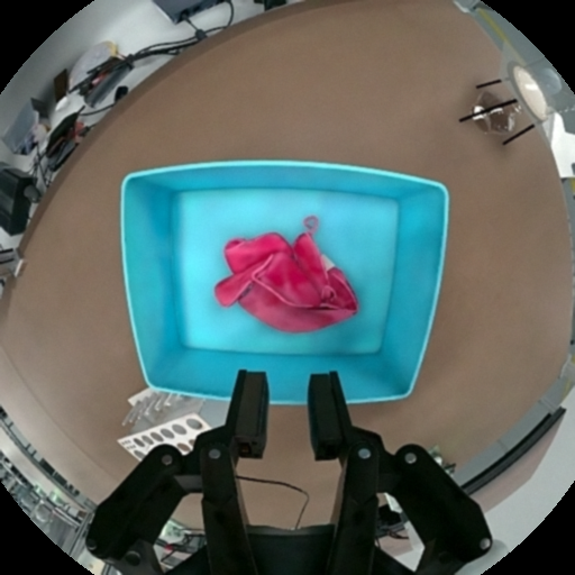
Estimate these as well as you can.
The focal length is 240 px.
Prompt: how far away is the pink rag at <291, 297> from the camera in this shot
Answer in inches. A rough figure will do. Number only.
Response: 11

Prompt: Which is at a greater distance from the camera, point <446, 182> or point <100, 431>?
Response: point <100, 431>

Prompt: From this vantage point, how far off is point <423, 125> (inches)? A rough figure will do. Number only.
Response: 10

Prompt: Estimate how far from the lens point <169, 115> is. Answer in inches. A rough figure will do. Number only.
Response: 10

